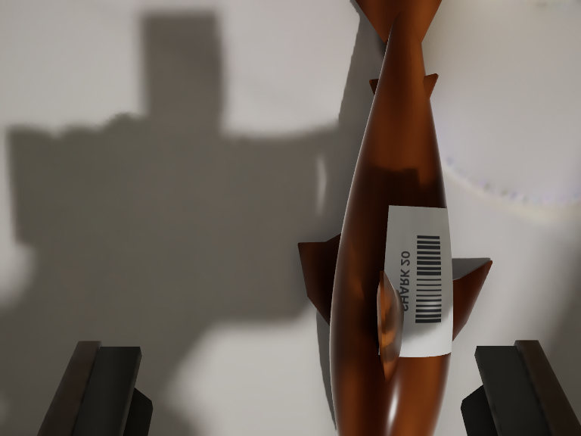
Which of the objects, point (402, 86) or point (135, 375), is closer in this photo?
point (135, 375)

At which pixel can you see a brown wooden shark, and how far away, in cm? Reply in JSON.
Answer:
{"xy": [396, 183], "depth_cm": 18.5}

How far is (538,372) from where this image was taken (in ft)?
0.375

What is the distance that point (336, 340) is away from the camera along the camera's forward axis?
192mm

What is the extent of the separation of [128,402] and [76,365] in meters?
0.012

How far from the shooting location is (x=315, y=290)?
0.696 ft

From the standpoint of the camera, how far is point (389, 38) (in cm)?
19.7

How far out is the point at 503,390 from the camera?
0.368 ft

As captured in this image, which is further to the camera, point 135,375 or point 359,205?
point 359,205

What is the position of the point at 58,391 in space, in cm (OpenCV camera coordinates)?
(-4.0, 3.0, 11.1)

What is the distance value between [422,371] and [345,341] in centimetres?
2.4

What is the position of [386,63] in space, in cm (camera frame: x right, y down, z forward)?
(3.0, -4.7, 19.5)

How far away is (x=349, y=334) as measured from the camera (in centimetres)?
18.6

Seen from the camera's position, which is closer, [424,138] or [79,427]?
[79,427]

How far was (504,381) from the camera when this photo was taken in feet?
0.373

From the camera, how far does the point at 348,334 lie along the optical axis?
187 mm

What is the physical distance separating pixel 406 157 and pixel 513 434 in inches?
3.81
